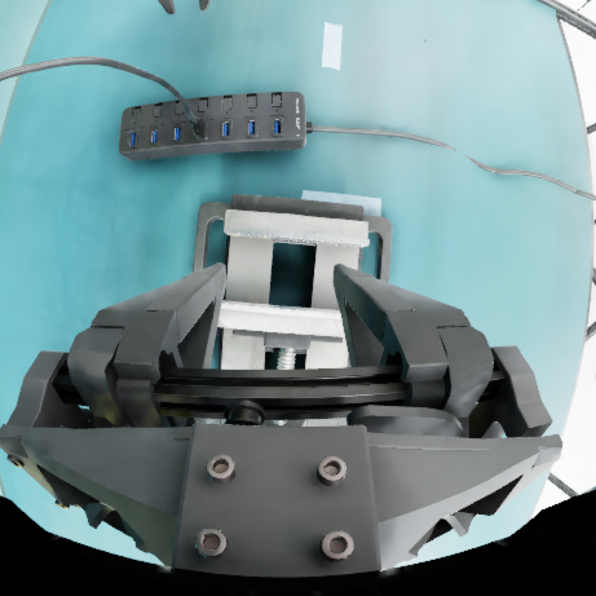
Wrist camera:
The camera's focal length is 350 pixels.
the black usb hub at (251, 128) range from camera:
0.26 metres.
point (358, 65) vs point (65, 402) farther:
Point (358, 65).
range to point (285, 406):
0.09 metres.
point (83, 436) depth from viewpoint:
0.06 metres.
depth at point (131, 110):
0.25 metres.
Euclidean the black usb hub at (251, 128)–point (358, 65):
0.13 metres.
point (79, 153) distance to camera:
0.28 metres.
